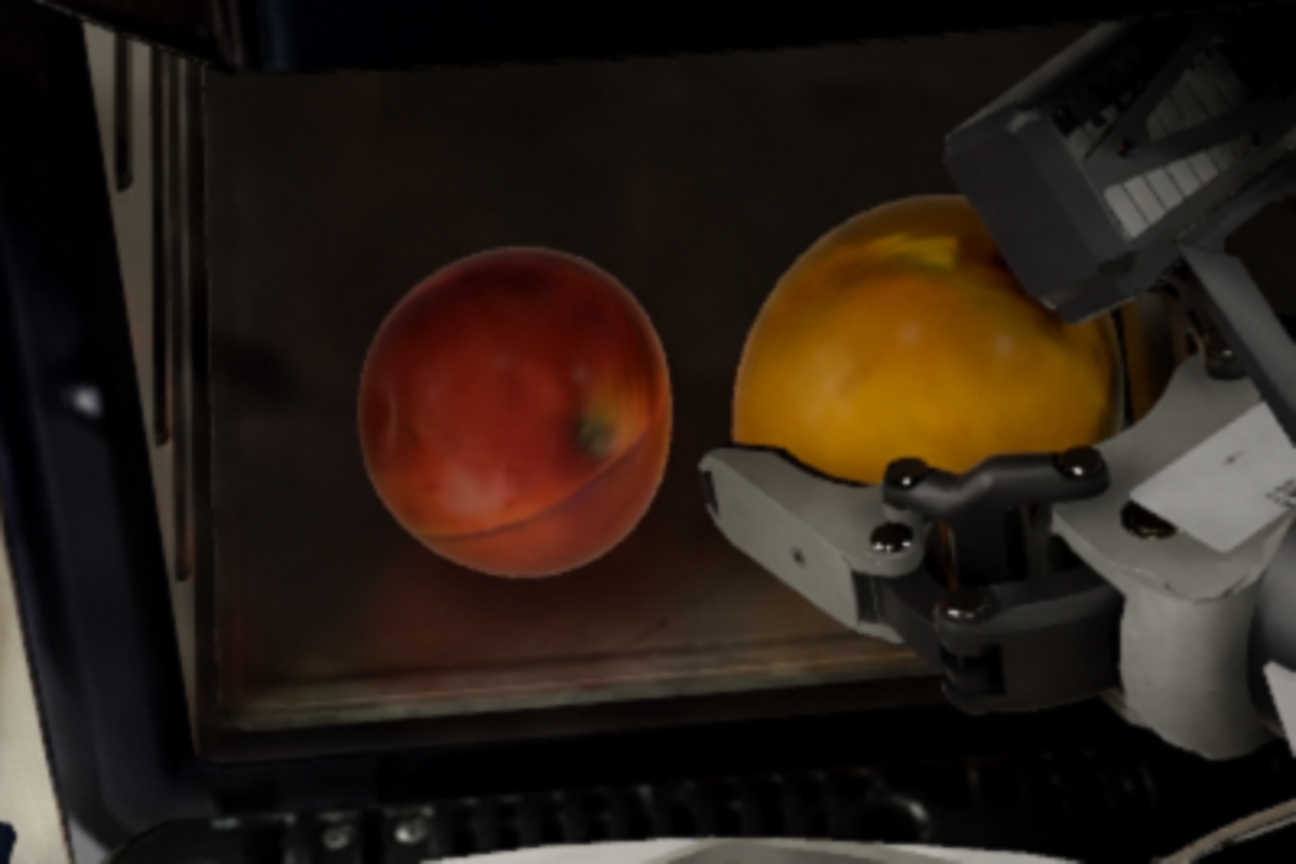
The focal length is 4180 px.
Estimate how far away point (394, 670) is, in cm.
82.5
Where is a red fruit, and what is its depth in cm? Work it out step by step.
Location: (547, 391)
Edge pixels: (514, 246), (514, 577)
Span in the image = 577 - 246 = 331 px
Physical span ≈ 6.4 cm
Distance from the camera = focal length · physical span / span in the image = 4180 · 6.4 / 331 = 80.8 cm
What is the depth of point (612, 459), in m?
0.80
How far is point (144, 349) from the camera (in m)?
0.76
